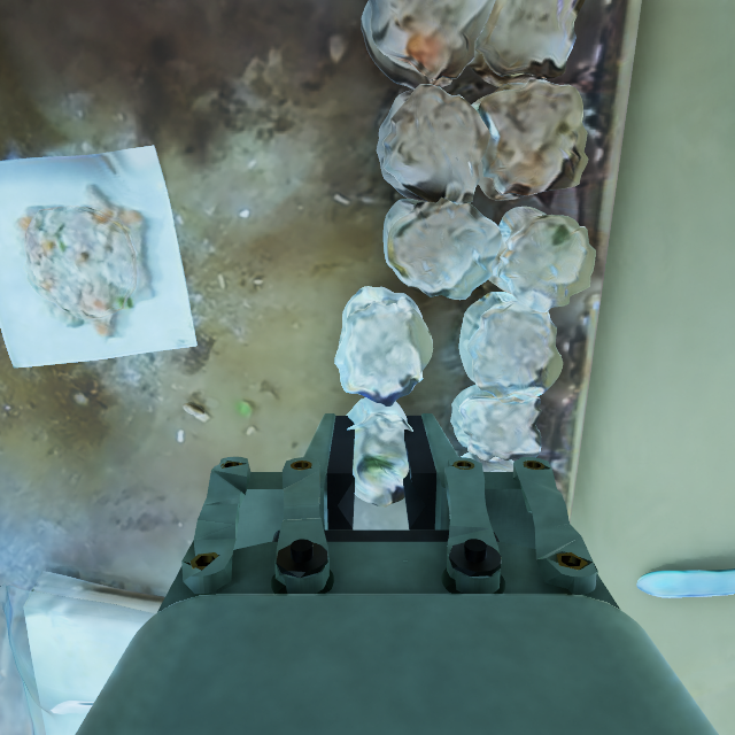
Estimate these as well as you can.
Seen from the camera, of the finished dumpling at <447, 257> and the spot at pixel <277, 616> the further one is the finished dumpling at <447, 257>.
Of the dumpling wrapper at <83, 260> and the spot at pixel <524, 721>, the more remote from the camera is the dumpling wrapper at <83, 260>.
Straight-line distance, the dumpling wrapper at <83, 260> to the finished dumpling at <447, 257>: 0.13 metres.
The estimated distance from the spot at pixel <277, 616> to the spot at pixel <524, 721> is 0.04 metres.
Looking at the spot at pixel <22, 531> and the spot at pixel <86, 218>, the one further back is the spot at pixel <22, 531>.
